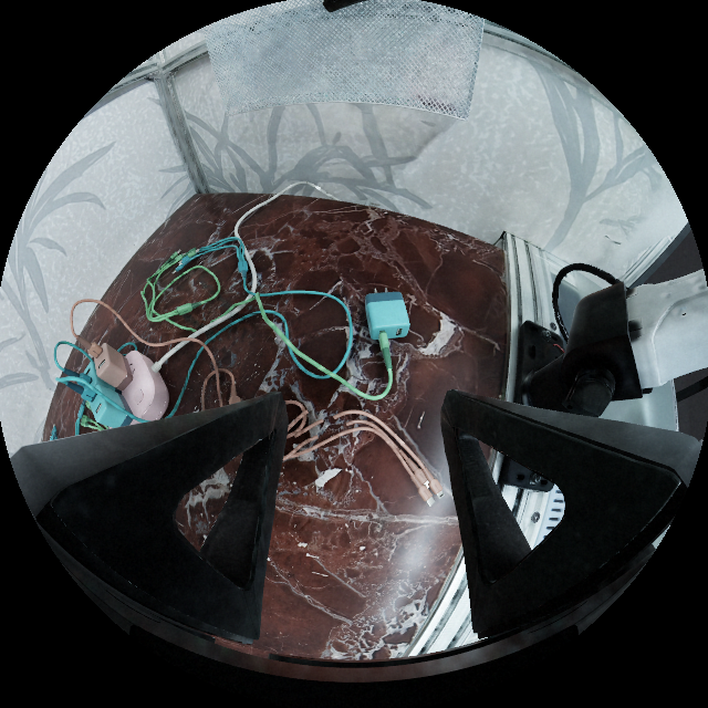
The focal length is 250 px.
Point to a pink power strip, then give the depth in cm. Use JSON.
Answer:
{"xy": [145, 406], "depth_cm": 20.1}

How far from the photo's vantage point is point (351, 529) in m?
0.188

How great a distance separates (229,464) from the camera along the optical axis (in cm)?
21.0

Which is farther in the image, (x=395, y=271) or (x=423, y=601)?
(x=395, y=271)

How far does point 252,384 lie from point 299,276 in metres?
0.152

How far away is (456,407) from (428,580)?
226 mm

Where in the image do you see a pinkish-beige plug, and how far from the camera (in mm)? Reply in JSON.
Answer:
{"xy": [105, 364], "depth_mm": 170}

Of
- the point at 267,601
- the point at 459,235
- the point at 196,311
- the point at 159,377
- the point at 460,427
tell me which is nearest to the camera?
the point at 460,427

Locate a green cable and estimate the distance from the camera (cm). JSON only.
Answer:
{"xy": [177, 311], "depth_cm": 25.9}

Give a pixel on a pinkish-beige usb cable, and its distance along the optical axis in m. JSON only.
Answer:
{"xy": [422, 477], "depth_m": 0.203}

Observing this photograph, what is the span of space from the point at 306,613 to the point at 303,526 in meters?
0.105

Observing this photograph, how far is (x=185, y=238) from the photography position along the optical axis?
1.185 feet

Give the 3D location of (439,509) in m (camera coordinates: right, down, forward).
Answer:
(0.081, 0.148, 0.194)

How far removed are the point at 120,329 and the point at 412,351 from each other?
450 millimetres

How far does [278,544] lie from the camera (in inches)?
7.03

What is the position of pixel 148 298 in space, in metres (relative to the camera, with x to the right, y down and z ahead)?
(-0.336, -0.092, 0.302)

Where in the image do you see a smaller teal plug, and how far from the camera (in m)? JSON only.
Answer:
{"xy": [382, 322], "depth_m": 0.244}

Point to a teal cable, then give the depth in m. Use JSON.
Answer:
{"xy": [243, 266], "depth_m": 0.303}

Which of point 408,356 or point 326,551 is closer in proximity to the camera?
point 326,551

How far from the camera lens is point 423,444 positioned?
8.74 inches

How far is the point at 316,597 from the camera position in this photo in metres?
0.154

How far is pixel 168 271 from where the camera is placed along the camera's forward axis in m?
0.325

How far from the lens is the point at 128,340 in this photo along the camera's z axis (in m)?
0.270
